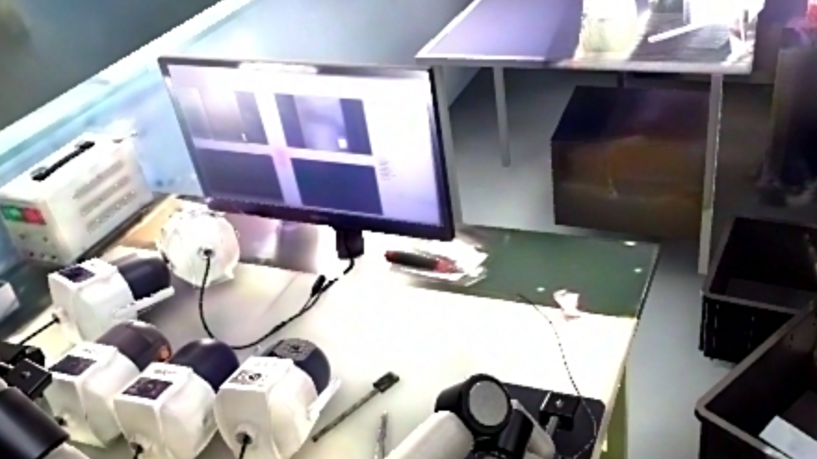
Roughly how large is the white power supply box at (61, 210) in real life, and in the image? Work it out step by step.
Actual size ≈ 29.8 cm
Edge pixels: (15, 241), (139, 160)
Size in pixels = sqrt((139 - 15)^2 + (241 - 160)^2) = 148 px
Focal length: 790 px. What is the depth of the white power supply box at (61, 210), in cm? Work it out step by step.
Depth = focal length * actual size / size in pixels = 790 * 29.8 / 148 = 159.1 cm
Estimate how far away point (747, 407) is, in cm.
188.1
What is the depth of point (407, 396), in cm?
122.4
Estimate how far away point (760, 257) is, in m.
2.458
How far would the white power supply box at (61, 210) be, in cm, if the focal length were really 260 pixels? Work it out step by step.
Depth = focal length * actual size / size in pixels = 260 * 29.8 / 148 = 52.4 cm
